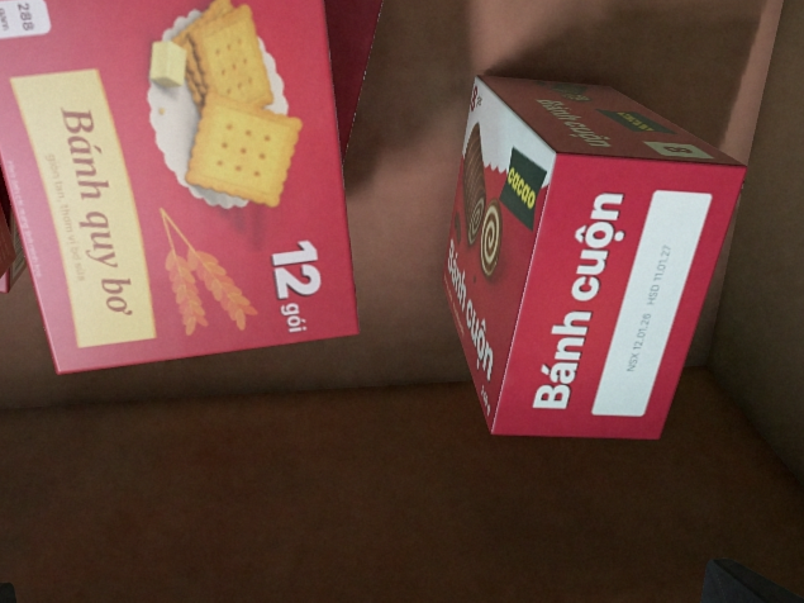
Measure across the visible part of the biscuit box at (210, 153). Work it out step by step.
Real size ≈ 9.1 cm
Edges: (5, 181), (339, 136)
Size in the image = sqrt((339 - 5)^2 + (181 - 136)^2) = 337 px
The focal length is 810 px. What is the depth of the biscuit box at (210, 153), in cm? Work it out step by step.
Distance = focal length * real size / size in the image = 810 * 9.1 / 337 = 21.9 cm
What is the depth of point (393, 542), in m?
0.30
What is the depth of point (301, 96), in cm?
21.5
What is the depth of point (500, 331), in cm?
26.2
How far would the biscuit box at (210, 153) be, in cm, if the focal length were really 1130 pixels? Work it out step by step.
Distance = focal length * real size / size in the image = 1130 * 9.1 / 337 = 30.5 cm
